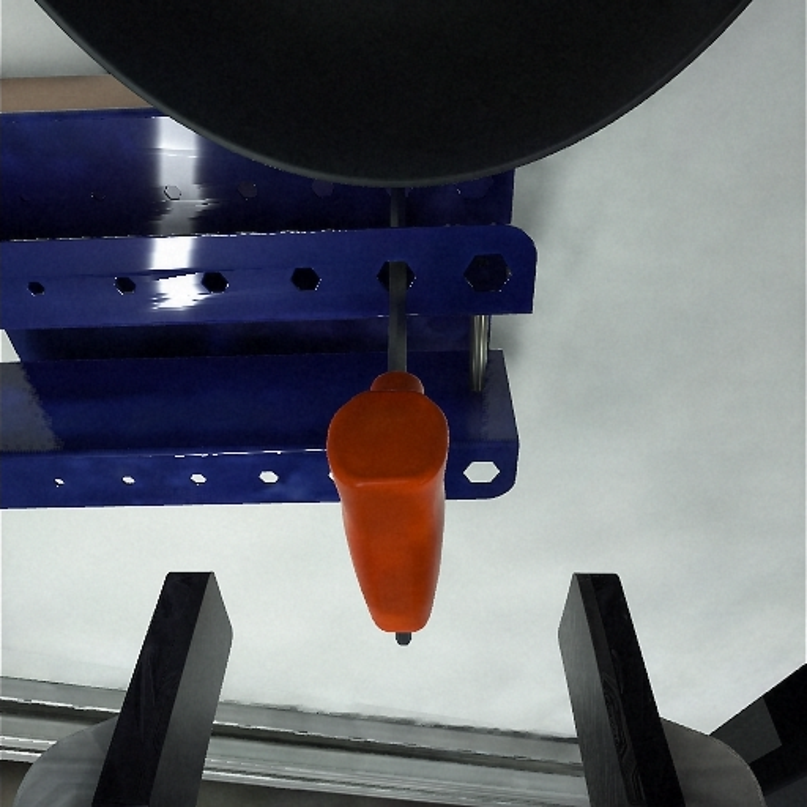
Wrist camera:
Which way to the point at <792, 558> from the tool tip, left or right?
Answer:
right
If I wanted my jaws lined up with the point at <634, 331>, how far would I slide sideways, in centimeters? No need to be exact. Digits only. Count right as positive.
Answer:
9
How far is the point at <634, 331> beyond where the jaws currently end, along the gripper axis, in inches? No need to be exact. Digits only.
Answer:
6
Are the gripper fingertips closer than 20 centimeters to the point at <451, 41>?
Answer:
yes
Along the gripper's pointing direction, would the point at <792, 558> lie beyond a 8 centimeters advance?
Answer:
yes
